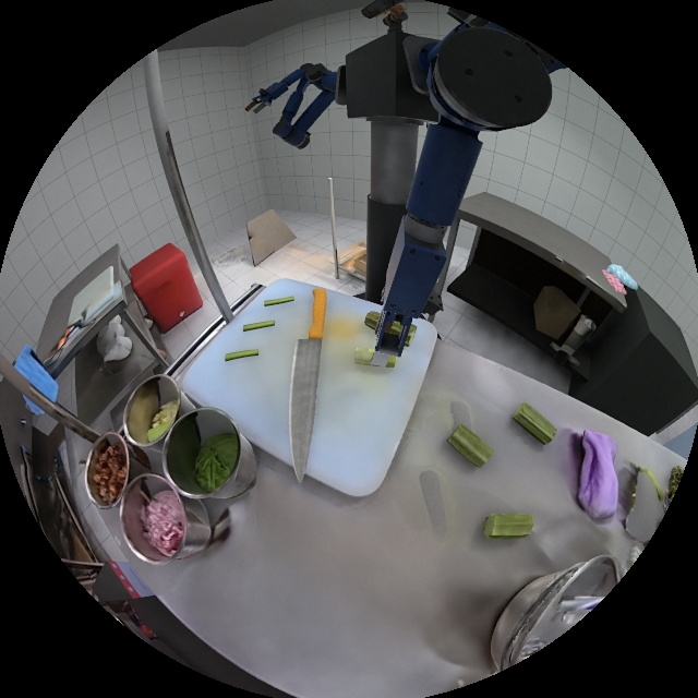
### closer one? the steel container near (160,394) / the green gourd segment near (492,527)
The green gourd segment

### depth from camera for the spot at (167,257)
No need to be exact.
About 144 centimeters

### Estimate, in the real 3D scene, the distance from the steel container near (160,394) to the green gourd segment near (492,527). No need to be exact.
About 57 centimeters

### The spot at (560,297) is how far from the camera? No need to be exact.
About 123 centimeters

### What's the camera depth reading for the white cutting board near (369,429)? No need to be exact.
About 33 centimeters

